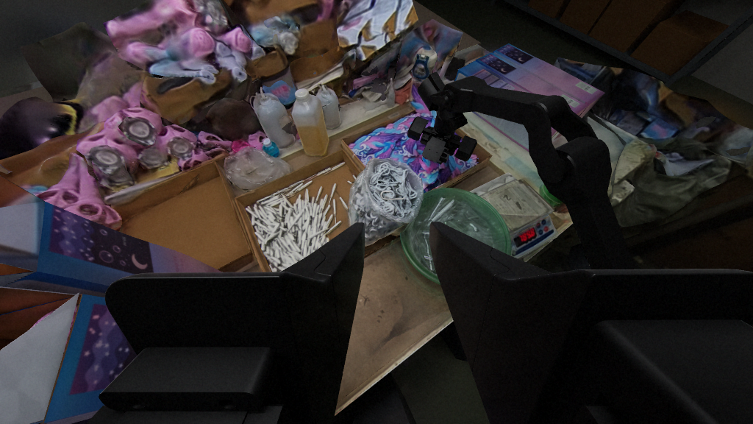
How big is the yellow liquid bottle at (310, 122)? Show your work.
True size ≈ 18.5 cm
Edge pixels: (304, 102), (322, 154)
Size in the image = √((322 - 304)² + (154 - 102)²) = 55 px
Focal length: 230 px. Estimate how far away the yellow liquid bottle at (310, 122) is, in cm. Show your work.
Distance from the camera = focal length × true size / size in the image = 230 × 18.5 / 55 = 77.4 cm
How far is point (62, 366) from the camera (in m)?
0.18
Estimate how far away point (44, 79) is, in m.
0.86
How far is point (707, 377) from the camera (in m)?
0.03
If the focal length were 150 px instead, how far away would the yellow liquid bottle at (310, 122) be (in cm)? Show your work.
Distance from the camera = focal length × true size / size in the image = 150 × 18.5 / 55 = 50.5 cm
